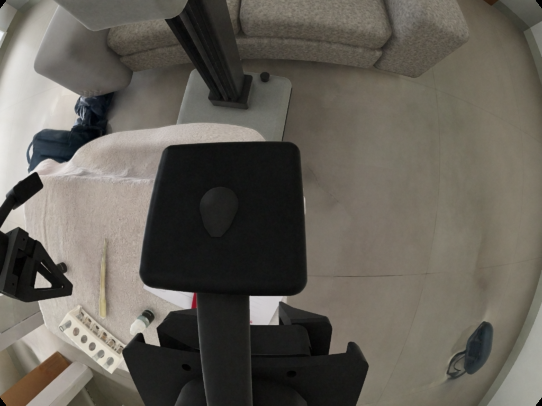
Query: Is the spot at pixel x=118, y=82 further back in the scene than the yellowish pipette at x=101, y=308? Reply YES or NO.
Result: YES
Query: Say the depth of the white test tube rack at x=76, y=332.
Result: Approximately 0.276 m
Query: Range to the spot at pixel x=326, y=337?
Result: Approximately 0.098 m
